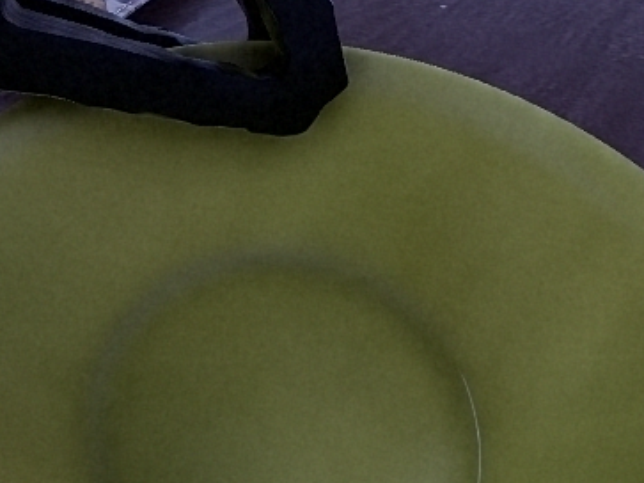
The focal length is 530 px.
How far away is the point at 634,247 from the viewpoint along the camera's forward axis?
9.5cm

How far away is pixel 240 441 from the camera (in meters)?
0.097

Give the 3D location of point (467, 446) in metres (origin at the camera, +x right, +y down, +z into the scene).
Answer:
(0.026, 0.039, 0.107)

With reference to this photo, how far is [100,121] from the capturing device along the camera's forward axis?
0.093m

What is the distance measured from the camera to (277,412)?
0.103 metres

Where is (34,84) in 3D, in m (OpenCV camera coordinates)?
(-0.043, -0.023, 0.072)

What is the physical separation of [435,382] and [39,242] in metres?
0.083

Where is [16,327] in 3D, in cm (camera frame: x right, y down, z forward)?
(-5.1, 1.5, 8.1)

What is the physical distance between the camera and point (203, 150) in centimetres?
11.3

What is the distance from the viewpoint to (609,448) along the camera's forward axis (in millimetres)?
90

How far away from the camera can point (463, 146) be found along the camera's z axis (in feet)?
0.370

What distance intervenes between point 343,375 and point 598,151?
61mm

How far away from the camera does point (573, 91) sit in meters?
0.218

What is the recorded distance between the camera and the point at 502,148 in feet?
0.358
